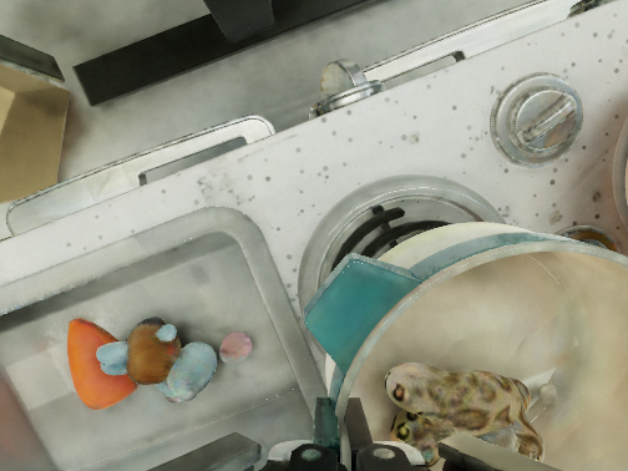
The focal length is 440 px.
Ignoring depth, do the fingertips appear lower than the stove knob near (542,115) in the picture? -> Yes.
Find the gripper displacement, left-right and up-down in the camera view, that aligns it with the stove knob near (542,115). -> Right: 4.6 inches and up: 5.0 inches.
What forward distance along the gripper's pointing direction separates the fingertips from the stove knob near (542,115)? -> Roughly 3.8 inches.
